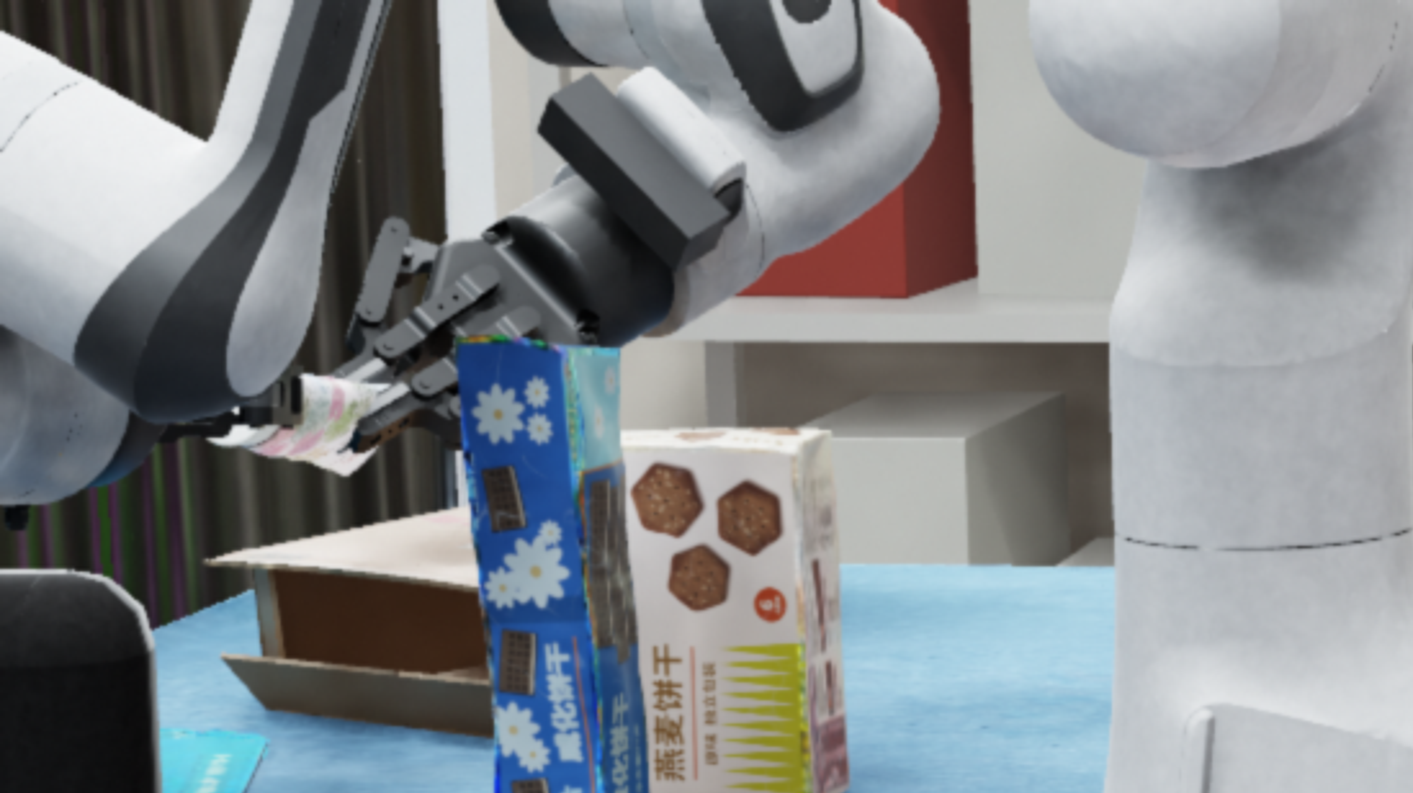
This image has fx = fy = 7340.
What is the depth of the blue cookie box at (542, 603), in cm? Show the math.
True size ≈ 6.0 cm
Opposite edges: (481, 608), (633, 596)
Apparent size = √((633 − 481)² + (608 − 596)²) = 152 px
Depth = focal length × true size ÷ apparent size = 7340 × 6.0 ÷ 152 = 289.7 cm
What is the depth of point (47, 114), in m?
2.70
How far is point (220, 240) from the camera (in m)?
2.67
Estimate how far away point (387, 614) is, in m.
3.30
